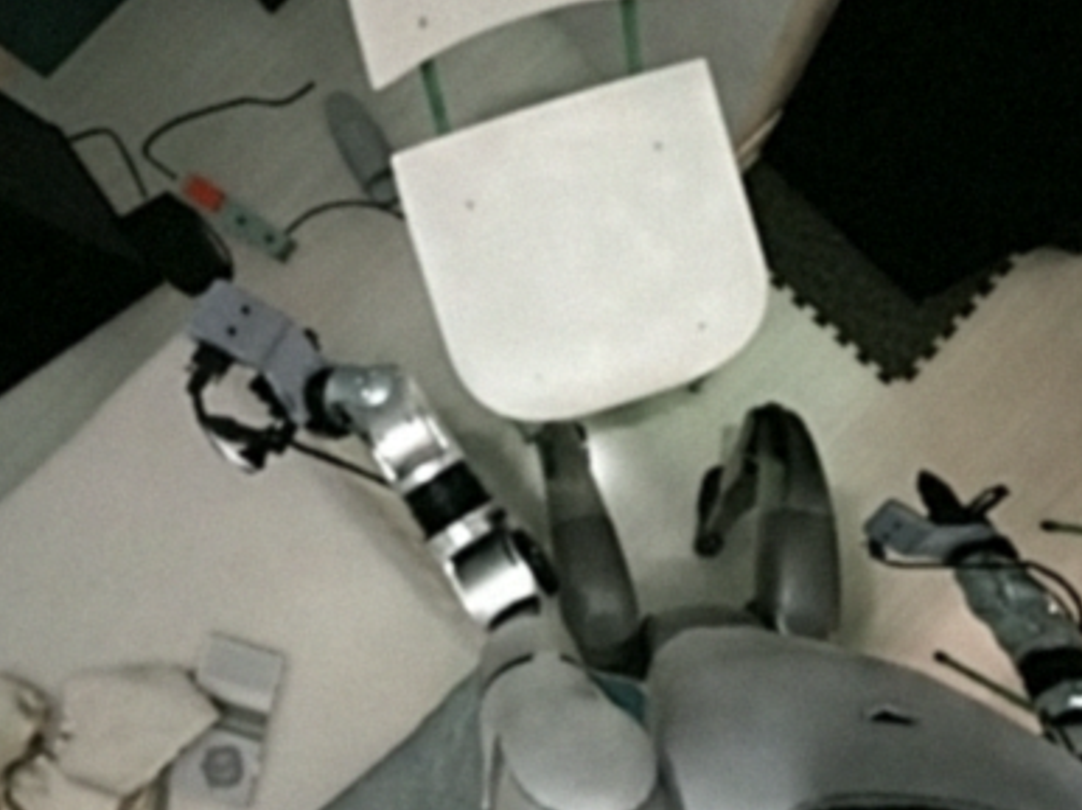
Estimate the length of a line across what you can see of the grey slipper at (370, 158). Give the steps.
Physical span ~ 27.8 cm
Opposite edges: (336, 91), (393, 204)
Span in the image = sqrt((393 - 336)**2 + (204 - 91)**2) = 127 px
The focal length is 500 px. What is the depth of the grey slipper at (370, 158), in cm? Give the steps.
Distance from the camera = focal length * physical span / span in the image = 500 * 27.8 / 127 = 109.4 cm
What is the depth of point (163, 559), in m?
0.680
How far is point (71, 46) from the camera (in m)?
1.107
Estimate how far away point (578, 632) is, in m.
0.560
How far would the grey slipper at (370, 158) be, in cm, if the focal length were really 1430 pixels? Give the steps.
Distance from the camera = focal length * physical span / span in the image = 1430 * 27.8 / 127 = 313.0 cm
